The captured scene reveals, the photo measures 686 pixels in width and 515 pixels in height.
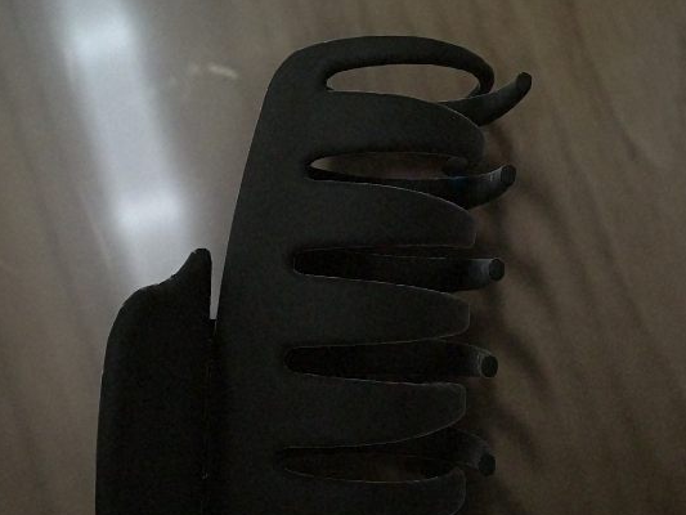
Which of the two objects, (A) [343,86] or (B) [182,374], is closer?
(B) [182,374]

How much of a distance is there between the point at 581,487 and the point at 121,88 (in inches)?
3.96

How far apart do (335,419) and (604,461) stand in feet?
0.183

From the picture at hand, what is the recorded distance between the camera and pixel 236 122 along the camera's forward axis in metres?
0.129

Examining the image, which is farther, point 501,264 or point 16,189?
point 16,189

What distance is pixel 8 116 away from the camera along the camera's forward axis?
12.9 cm

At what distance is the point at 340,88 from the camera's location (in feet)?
0.424

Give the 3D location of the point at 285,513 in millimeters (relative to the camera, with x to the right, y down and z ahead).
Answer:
(-7, 31, 92)

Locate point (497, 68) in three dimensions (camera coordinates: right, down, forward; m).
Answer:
(0.026, -0.032, 0.129)

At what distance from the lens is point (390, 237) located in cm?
9.5

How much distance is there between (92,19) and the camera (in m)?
0.131

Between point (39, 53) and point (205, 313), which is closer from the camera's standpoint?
point (205, 313)

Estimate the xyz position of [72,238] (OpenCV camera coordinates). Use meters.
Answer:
(-0.045, -0.003, 0.128)

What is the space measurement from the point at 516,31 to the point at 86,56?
7.3 cm

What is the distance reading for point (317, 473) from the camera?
0.409ft

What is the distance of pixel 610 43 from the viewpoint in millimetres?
130

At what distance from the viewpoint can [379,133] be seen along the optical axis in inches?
3.82

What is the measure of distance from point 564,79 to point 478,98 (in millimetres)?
24

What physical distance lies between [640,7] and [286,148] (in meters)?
0.070

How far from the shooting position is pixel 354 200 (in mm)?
95

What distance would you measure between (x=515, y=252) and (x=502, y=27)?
3.8 cm
